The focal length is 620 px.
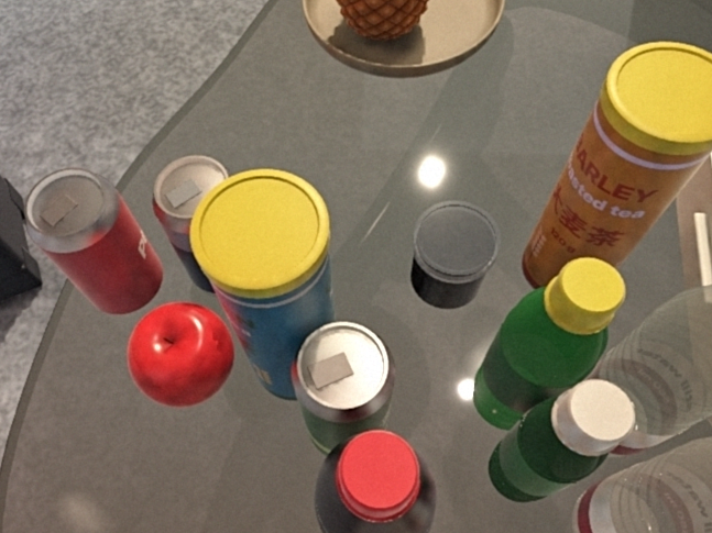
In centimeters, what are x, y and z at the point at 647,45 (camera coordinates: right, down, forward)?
(15.6, -11.8, 34.8)

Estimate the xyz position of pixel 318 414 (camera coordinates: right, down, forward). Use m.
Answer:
(-0.021, 0.080, 0.329)

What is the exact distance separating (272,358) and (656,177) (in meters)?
0.238

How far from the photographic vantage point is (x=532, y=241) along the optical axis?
18.90 inches

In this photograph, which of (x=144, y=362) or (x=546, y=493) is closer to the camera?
(x=546, y=493)

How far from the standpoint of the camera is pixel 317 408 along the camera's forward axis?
0.327 metres

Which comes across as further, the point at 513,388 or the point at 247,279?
the point at 513,388

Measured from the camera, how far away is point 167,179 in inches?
16.51

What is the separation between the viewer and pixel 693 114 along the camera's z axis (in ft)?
1.075

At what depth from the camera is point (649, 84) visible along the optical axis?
33.8 cm

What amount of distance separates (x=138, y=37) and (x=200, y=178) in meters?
0.907

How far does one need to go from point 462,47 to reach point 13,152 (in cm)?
82.9

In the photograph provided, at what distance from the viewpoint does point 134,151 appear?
3.454 feet

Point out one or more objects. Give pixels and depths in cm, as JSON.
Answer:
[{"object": "can", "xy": [113, 245], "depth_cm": 41.2}, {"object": "red apple", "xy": [177, 373], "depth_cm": 39.9}, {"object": "water bottle", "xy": [659, 522], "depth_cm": 29.7}, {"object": "small green bottle", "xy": [574, 418], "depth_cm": 28.4}, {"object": "tea caddy", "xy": [263, 220], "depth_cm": 30.1}]

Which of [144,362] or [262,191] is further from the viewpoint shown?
[144,362]

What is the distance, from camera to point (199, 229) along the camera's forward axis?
29.8cm

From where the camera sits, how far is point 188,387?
0.404 m
